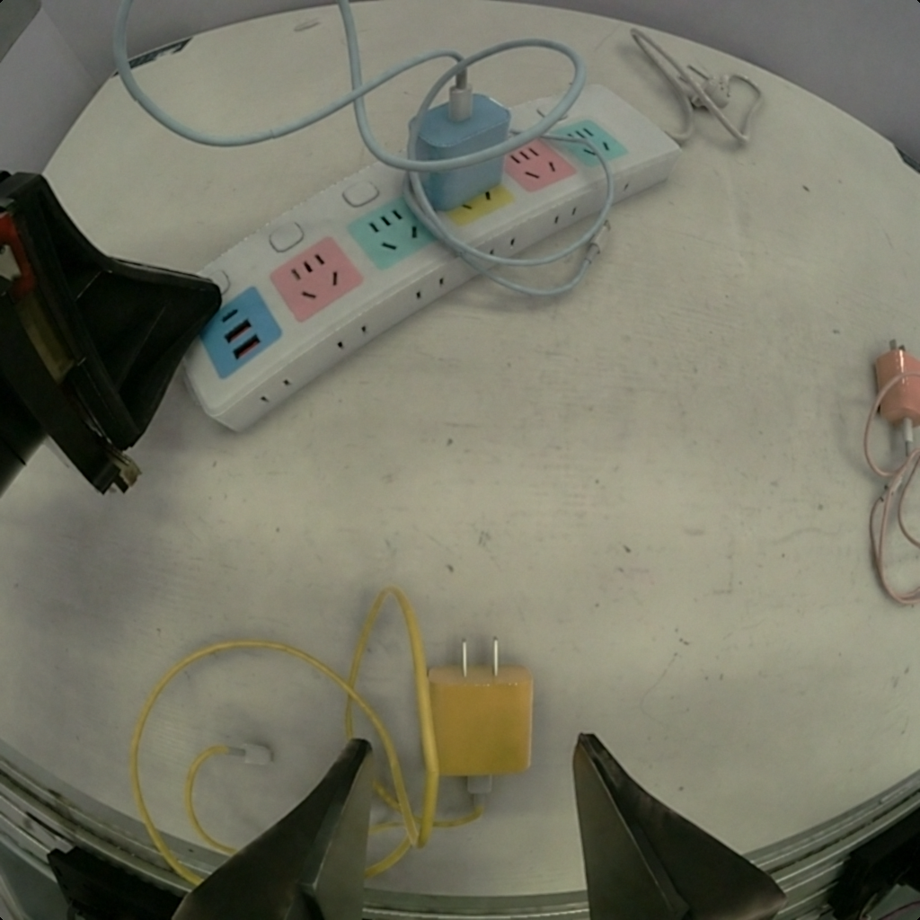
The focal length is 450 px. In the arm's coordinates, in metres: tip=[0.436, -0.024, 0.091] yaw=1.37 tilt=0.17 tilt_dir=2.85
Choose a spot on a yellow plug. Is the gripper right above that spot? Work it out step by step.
Yellow plug: at (487, 712)
Spot straight below the gripper: (469, 724)
Gap right in the picture ~ 0.007 m
Gap up in the picture ~ 0.006 m
Picture right, in the arm's axes = (cos(yaw), sin(yaw)) = (cos(1.37), sin(1.37)) = (0.199, 0.980)
Picture up, in the arm's axes = (-sin(yaw), cos(yaw)) = (-0.980, 0.199)
Move = gap right * picture right + gap up * picture up = 0.007 * (0.199, 0.980) + 0.006 * (-0.980, 0.199) = (-0.004, 0.008) m
New position = tip + move = (0.436, -0.024) + (-0.004, 0.008) = (0.432, -0.016) m
Distance to move = sqrt((-0.004)**2 + 0.008**2) = 0.009 m
Lined up (within 0.02 m)? 0.009 < 0.02, so yes
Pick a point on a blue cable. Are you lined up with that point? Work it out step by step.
Blue cable: at (596, 246)
Spot straight below the gripper: (469, 724)
Gap right in the picture ~ 0.069 m
Gap up in the picture ~ 0.224 m
Picture right, in the arm's axes = (cos(yaw), sin(yaw)) = (cos(1.37), sin(1.37)) = (0.199, 0.980)
Picture up, in the arm's axes = (-sin(yaw), cos(yaw)) = (-0.980, 0.199)
Move = gap right * picture right + gap up * picture up = 0.069 * (0.199, 0.980) + 0.224 * (-0.980, 0.199) = (-0.206, 0.112) m
New position = tip + move = (0.436, -0.024) + (-0.206, 0.112) = (0.230, 0.088) m
Distance to move = sqrt((-0.206)**2 + 0.112**2) = 0.234 m
Lined up (within 0.02 m)? 0.234 >= 0.02, so no
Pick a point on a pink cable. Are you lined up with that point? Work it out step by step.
Pink cable: at (892, 485)
Spot straight below the gripper: (469, 724)
Gap right in the picture ~ 0.265 m
Gap up in the picture ~ 0.092 m
Picture right, in the arm's axes = (cos(yaw), sin(yaw)) = (cos(1.37), sin(1.37)) = (0.199, 0.980)
Picture up, in the arm's axes = (-sin(yaw), cos(yaw)) = (-0.980, 0.199)
Move = gap right * picture right + gap up * picture up = 0.265 * (0.199, 0.980) + 0.092 * (-0.980, 0.199) = (-0.037, 0.278) m
New position = tip + move = (0.436, -0.024) + (-0.037, 0.278) = (0.399, 0.254) m
Distance to move = sqrt((-0.037)**2 + 0.278**2) = 0.280 m
Lined up (within 0.02 m)? 0.280 >= 0.02, so no
